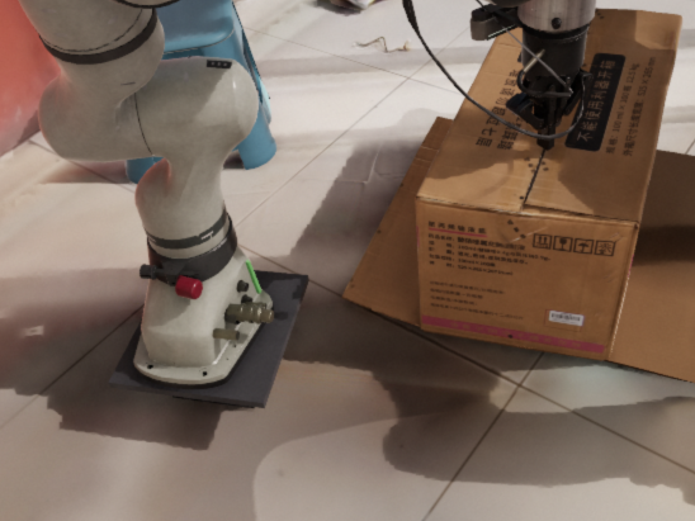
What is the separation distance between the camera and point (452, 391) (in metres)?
1.13

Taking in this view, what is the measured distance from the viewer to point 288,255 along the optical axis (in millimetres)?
1365

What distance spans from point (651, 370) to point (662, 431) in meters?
0.10

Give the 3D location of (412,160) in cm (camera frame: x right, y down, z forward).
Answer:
(12.7, -19.6, 152.2)

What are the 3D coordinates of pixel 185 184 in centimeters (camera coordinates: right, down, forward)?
(-19.4, -9.1, 93.1)

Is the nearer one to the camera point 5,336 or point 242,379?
point 242,379

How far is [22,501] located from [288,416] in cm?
38.3

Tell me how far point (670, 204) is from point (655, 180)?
0.07m

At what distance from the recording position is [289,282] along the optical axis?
1177 millimetres

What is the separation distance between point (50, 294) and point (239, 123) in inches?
25.56

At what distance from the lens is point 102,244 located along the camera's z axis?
1.44 meters

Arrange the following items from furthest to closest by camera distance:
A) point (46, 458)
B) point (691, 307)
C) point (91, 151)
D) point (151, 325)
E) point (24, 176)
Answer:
point (24, 176) > point (691, 307) > point (46, 458) > point (151, 325) > point (91, 151)

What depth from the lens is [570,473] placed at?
1.02 m

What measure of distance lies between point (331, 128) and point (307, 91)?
159 millimetres

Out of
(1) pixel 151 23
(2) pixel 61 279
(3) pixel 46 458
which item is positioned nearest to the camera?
(1) pixel 151 23

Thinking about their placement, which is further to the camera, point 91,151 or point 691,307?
point 691,307

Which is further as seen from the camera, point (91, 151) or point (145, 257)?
point (145, 257)

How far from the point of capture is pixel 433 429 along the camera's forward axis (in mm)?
1088

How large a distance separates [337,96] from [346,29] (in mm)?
295

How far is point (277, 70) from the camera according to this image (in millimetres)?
1812

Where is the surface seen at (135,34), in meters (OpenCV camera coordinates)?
(-0.201, -0.214, 0.735)

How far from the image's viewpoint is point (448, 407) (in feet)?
3.64

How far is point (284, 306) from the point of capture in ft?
3.75
